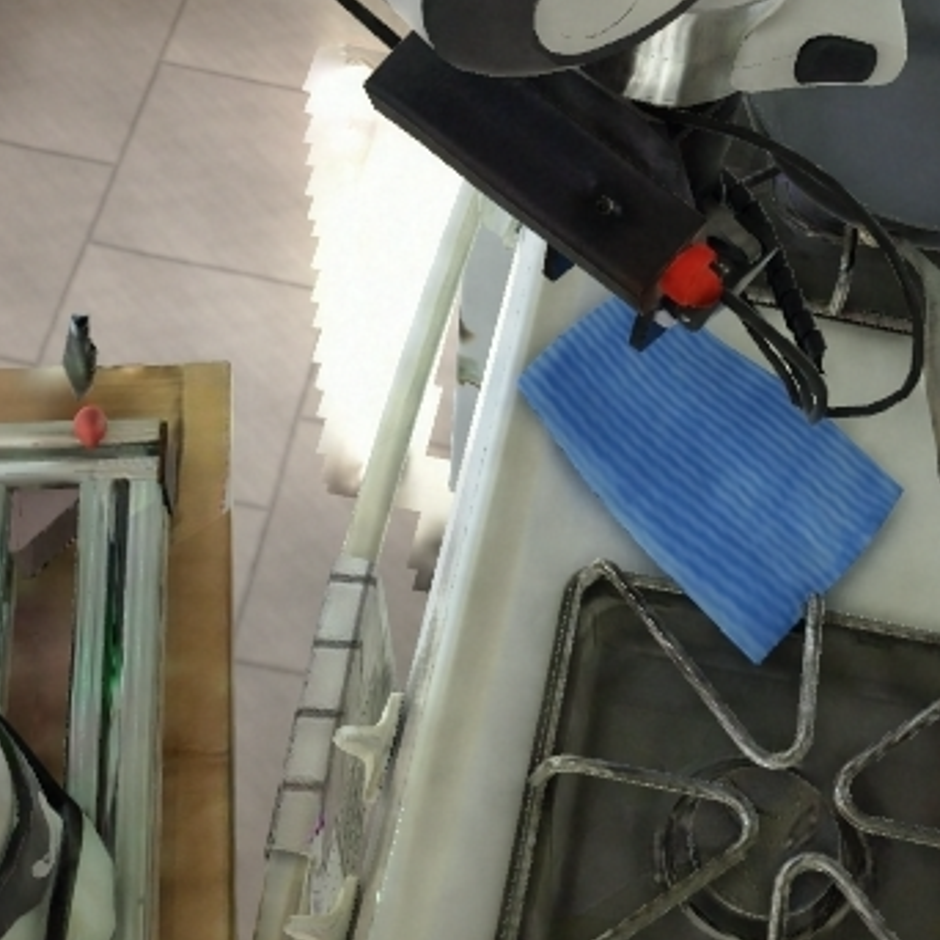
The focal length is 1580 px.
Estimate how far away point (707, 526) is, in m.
0.754
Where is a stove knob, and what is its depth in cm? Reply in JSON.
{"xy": [364, 748], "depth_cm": 73.1}
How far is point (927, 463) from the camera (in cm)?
79.9
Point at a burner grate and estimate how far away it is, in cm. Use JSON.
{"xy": [812, 606], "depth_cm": 70.8}
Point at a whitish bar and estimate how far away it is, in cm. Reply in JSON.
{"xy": [435, 311], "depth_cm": 97.0}
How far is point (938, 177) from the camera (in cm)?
83.9
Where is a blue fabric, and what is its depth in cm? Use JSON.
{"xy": [674, 446], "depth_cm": 77.7}
